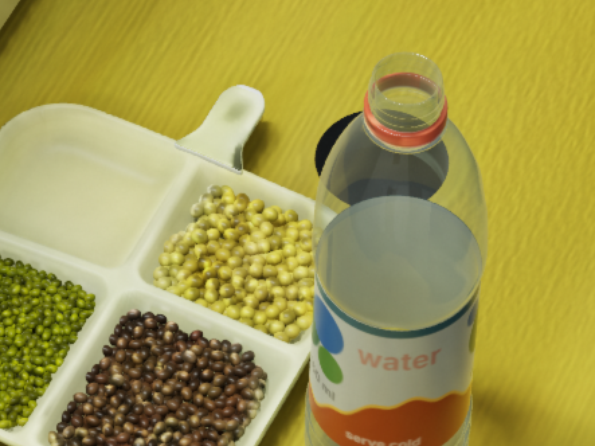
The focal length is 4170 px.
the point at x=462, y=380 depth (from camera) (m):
1.6
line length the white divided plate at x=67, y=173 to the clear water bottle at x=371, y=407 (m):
0.2
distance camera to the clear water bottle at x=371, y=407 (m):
1.6
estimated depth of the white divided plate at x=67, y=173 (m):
1.7
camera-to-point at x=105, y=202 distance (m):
1.7
